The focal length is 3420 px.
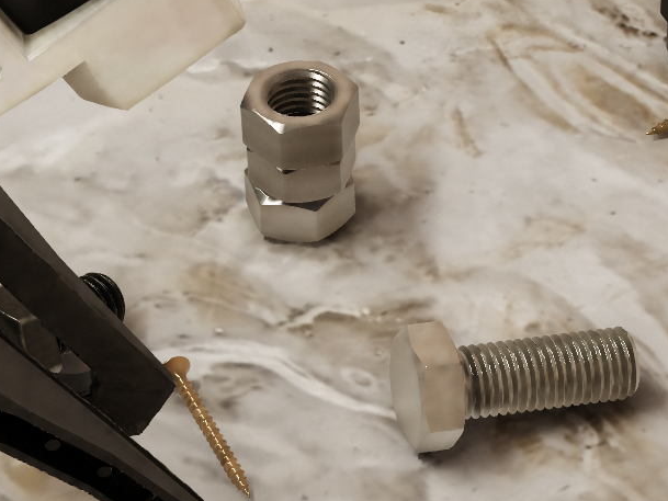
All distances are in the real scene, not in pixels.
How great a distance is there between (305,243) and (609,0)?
0.11 meters

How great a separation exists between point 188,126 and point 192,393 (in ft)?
0.31

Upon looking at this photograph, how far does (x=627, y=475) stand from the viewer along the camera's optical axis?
70.3 centimetres

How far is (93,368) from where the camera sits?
0.62 meters

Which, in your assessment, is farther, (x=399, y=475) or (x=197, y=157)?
(x=197, y=157)

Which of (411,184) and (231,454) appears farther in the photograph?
(411,184)

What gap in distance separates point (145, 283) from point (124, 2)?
224mm

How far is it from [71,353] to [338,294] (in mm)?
60

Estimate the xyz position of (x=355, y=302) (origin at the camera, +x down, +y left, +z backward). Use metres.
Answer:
(0.011, -0.005, -0.745)

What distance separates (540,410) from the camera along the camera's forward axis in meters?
0.72

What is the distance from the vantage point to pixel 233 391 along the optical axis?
0.72 metres

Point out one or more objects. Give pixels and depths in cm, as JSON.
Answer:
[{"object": "silver nut", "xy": [320, 141], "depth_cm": 73.8}, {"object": "silver screw", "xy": [584, 369], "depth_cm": 70.7}]

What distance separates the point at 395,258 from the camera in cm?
75.5

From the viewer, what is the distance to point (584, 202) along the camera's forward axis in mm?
767

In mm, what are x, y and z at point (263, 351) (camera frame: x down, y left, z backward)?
(22, 15, -734)

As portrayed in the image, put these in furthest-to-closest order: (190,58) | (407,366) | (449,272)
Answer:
(449,272) > (407,366) > (190,58)

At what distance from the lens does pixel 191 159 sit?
2.567ft

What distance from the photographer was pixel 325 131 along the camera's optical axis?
737 mm
